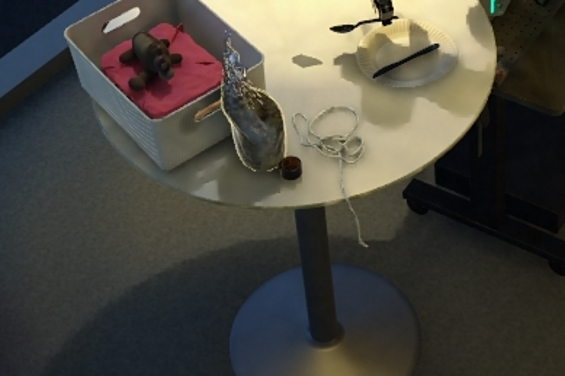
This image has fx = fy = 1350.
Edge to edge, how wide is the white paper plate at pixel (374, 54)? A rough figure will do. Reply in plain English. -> The white paper plate at pixel (374, 54) measures 23 cm across.
